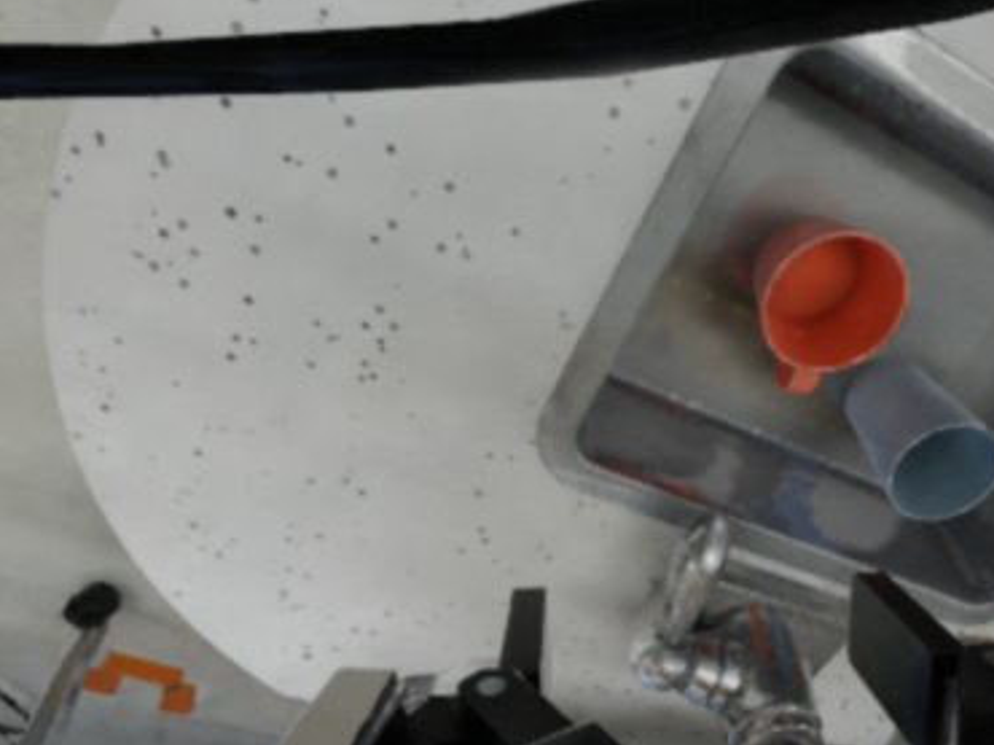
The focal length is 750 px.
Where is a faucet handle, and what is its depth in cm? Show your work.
Location: (670, 660)
Opposite edges: (664, 691), (723, 513)
Apparent size = sqrt((723 - 664)^2 + (691 - 513)^2) = 188 px
True size: about 7.3 cm
Distance = focal length * true size / apparent size = 750 * 7.3 / 188 = 29.1 cm
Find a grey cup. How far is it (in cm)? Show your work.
Location: (930, 474)
Opposite edges: (849, 388), (980, 500)
Apparent size = sqrt((980 - 849)^2 + (500 - 388)^2) = 172 px
True size: about 7.6 cm
Distance = focal length * true size / apparent size = 750 * 7.6 / 172 = 33.1 cm
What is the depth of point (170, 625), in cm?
110.1
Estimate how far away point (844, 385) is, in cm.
35.9
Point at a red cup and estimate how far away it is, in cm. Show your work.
Location: (818, 270)
Opposite edges: (810, 215), (852, 362)
Apparent size = sqrt((852 - 810)^2 + (362 - 215)^2) = 153 px
True size: about 6.1 cm
Distance = focal length * true size / apparent size = 750 * 6.1 / 153 = 29.9 cm
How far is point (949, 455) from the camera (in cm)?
34.0
